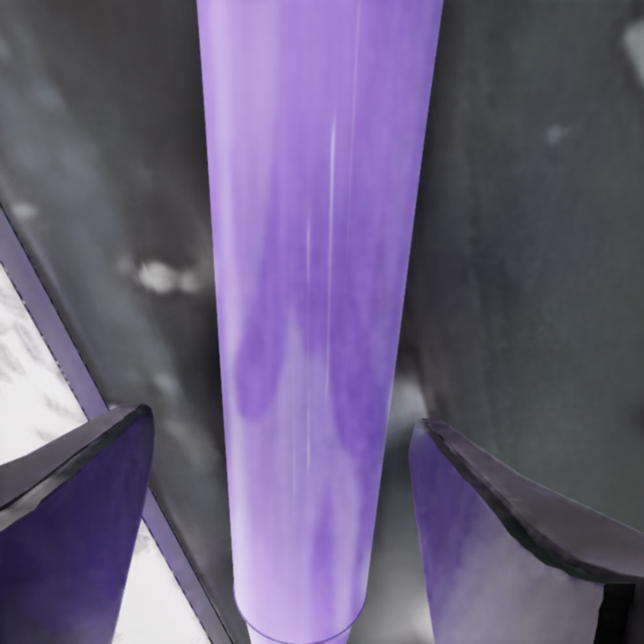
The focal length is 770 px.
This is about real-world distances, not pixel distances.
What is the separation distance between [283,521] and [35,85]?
0.295 feet

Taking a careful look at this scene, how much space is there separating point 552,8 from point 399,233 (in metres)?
0.046

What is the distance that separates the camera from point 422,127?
0.364 ft

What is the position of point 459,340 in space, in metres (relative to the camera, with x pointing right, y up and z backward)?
(0.028, -0.004, -0.160)

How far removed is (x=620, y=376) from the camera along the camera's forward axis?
0.541 ft

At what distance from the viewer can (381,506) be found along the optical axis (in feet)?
0.611

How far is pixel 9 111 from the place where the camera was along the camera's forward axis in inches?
5.33

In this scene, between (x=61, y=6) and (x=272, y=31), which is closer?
(x=272, y=31)

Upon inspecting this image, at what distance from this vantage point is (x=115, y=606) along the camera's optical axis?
0.410 ft

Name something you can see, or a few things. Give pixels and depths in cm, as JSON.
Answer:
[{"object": "purple stick", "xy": [311, 214], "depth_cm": 10.8}]

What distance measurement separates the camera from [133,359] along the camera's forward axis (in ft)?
0.536

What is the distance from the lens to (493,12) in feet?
0.413

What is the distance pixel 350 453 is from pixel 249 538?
33mm

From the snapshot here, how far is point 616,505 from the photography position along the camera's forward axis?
0.185 m

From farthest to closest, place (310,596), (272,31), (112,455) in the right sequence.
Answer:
(310,596) → (112,455) → (272,31)

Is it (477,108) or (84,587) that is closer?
(84,587)

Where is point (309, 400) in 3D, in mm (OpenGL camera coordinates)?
(-2, -13, -128)

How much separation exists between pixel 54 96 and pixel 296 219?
55 mm
